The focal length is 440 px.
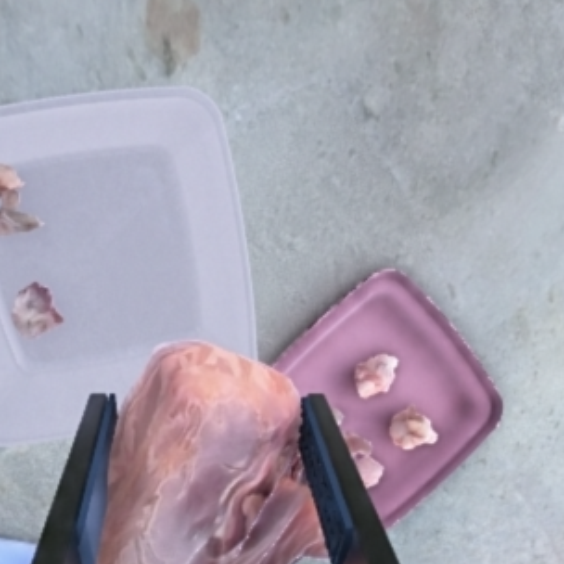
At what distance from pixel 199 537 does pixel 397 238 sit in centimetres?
26.0

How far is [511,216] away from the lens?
1.226 ft

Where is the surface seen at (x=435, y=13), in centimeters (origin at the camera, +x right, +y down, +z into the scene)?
(8.5, -16.1, 33.3)

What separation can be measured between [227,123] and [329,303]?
0.452 ft

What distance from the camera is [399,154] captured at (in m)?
0.336

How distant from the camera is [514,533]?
0.421 metres

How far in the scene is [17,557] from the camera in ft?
0.851

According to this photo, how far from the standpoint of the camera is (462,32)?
342 millimetres

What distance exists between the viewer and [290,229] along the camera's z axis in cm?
31.4

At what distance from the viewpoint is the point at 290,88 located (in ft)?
0.997

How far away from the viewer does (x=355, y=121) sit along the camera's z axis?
32.2cm

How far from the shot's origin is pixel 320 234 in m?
0.322

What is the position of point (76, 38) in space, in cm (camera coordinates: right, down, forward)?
(-12.1, -13.5, 25.5)

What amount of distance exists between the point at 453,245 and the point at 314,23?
0.175 meters

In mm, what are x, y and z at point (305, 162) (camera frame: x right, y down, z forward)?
(7, -73, 313)
